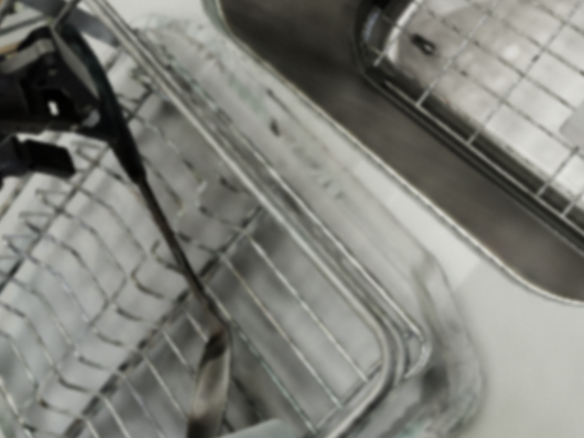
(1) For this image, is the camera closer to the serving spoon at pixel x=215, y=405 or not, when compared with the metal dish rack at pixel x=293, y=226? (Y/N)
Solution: N.
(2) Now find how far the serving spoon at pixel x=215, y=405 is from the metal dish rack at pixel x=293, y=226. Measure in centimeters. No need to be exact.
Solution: 16 cm.
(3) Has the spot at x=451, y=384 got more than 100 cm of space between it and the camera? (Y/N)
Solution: N.
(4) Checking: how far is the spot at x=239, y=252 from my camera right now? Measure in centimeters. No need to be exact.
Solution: 62 cm.
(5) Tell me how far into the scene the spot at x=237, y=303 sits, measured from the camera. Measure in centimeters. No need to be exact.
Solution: 62 cm.
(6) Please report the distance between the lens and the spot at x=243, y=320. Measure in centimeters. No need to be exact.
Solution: 62 cm.
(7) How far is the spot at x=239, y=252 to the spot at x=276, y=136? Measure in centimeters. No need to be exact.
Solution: 9 cm.
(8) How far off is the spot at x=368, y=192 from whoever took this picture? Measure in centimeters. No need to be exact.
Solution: 58 cm.
